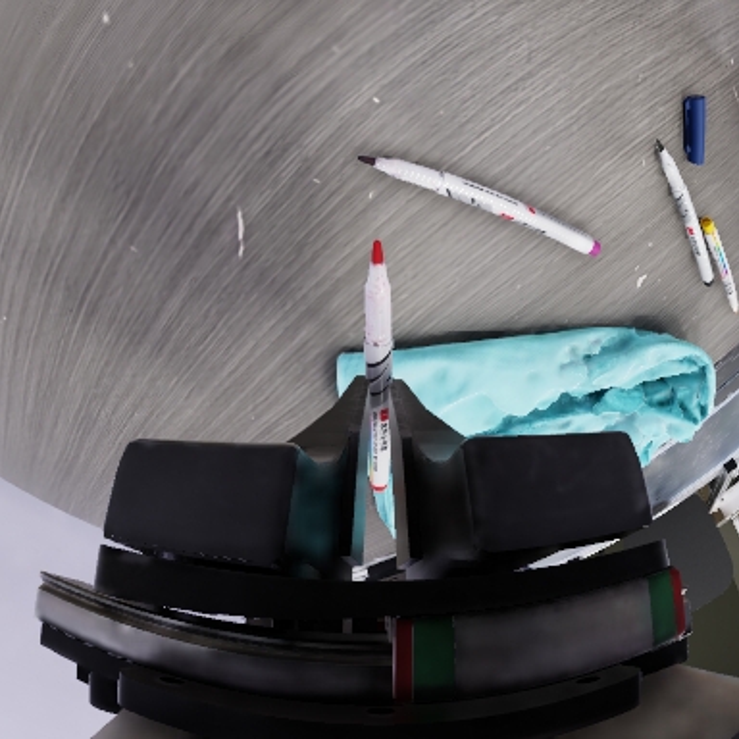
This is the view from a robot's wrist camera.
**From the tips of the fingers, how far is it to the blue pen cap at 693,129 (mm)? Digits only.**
221

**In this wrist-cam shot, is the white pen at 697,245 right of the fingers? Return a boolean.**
True

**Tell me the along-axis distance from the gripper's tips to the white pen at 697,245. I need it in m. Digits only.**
0.084

